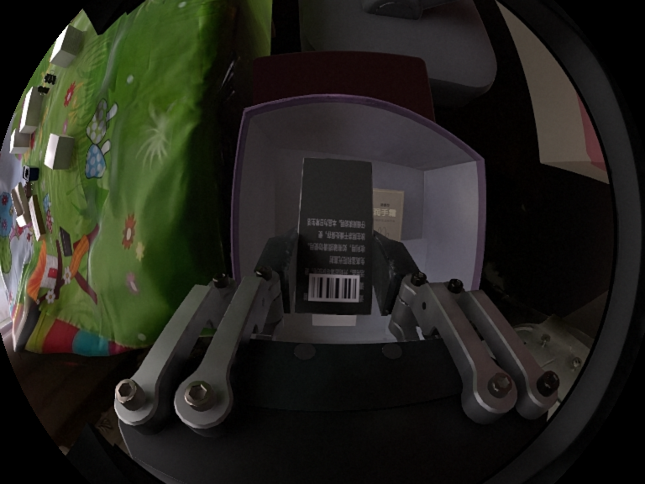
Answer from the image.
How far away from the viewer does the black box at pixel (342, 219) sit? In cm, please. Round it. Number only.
11
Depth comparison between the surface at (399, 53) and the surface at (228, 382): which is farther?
surface at (399, 53)
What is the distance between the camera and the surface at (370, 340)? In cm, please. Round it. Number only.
34
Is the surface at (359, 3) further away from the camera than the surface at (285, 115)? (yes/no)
Yes
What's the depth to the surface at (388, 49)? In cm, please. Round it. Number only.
39
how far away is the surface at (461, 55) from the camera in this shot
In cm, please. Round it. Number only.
39
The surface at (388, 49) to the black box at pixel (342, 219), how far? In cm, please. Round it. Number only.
54
